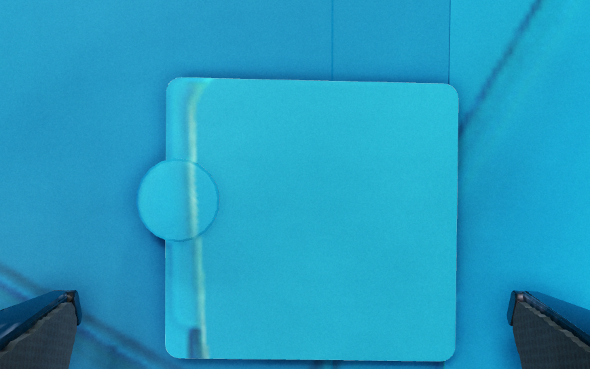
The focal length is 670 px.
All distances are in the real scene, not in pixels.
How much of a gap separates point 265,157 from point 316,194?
1.0cm

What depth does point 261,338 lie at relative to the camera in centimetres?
11.3

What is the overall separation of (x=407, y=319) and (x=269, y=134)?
39 millimetres

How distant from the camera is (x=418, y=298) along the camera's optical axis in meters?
0.113

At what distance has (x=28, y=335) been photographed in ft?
0.268

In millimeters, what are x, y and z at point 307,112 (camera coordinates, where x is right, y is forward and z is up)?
(2, 111, 12)

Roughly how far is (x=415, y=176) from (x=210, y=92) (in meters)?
0.037

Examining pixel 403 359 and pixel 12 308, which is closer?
pixel 12 308

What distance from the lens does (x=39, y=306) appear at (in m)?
0.090

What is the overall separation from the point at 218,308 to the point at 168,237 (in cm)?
1.5

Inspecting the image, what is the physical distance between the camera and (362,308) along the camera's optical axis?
0.113 metres

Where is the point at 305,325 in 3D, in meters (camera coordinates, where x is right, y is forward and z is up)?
(0.002, 0.113, -0.024)

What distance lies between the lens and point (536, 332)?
0.092 meters

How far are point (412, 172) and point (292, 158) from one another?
0.066 feet

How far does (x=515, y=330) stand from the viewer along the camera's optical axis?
0.100m

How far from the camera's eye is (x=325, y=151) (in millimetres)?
111

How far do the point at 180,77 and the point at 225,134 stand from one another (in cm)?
1.2

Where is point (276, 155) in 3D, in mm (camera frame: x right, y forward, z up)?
(-3, 112, 5)

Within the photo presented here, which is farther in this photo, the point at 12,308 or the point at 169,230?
the point at 169,230

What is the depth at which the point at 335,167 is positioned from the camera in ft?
0.366

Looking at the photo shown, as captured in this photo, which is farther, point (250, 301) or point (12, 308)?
point (250, 301)
